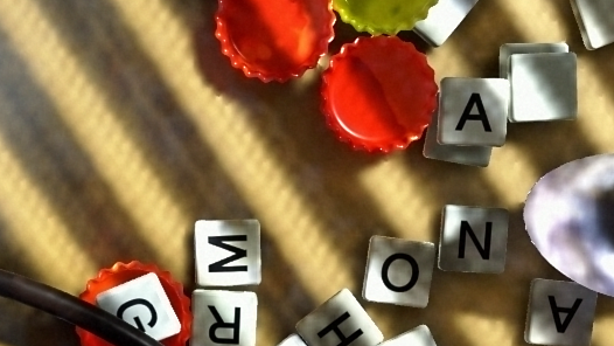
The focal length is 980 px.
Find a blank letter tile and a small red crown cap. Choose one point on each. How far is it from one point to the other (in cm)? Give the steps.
Blank letter tile: at (613, 0), depth ≈ 27.4 cm
Small red crown cap: at (280, 46), depth ≈ 27.7 cm
Gap across the image ≈ 9.3 cm
Depth gap = 27.7 - 27.4 = 0.3 cm
Distance = √(gap across the image² + depth gap²) = √(9.3² + 0.3²) = 9.3 cm
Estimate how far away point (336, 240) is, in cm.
28.4
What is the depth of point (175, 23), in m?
0.28
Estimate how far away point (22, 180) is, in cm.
28.1
